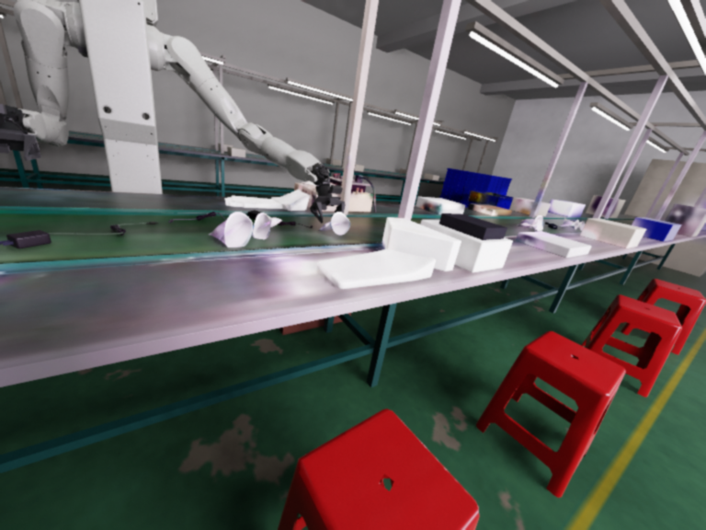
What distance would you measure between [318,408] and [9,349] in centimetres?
104.4

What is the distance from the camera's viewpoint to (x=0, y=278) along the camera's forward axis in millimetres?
519

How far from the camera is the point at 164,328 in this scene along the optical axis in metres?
0.462

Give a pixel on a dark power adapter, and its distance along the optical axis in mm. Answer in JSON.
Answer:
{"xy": [25, 240], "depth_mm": 646}

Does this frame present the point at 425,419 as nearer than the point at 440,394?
Yes

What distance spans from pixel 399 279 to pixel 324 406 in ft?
2.623

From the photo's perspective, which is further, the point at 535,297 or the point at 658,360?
the point at 535,297

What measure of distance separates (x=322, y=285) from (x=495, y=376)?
55.22 inches

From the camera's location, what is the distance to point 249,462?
986 mm

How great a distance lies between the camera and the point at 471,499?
0.560 metres

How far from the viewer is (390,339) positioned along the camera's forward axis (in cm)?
141.2

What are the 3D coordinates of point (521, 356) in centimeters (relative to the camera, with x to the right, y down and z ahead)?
(66.4, 36.0, 110.8)

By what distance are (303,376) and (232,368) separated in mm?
348

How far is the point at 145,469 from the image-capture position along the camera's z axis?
0.918m

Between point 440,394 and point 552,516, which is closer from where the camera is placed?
point 552,516

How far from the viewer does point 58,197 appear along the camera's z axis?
3.333 feet

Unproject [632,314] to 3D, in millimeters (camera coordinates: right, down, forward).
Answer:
(1621, 285, 1631)

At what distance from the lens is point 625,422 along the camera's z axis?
56.24 inches
